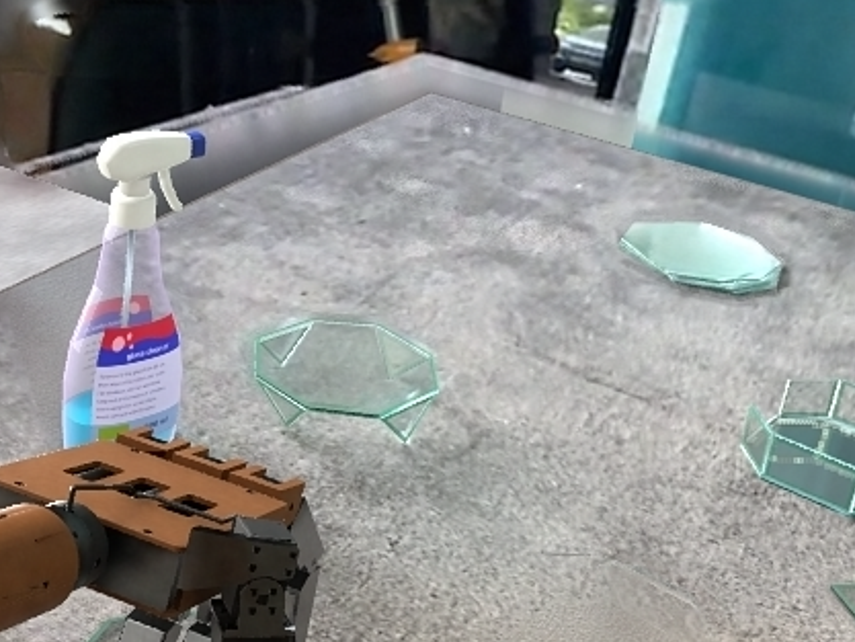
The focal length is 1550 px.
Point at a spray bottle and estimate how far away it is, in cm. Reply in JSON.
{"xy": [117, 396], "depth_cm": 112.4}
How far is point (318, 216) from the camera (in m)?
1.637
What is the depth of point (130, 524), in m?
0.726
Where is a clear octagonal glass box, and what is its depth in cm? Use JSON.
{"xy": [831, 421], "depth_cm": 133.0}
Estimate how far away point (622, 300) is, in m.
1.522
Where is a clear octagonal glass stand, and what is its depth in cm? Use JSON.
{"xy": [394, 368], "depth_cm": 126.6}
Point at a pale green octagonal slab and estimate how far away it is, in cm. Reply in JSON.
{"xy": [704, 243], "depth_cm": 164.3}
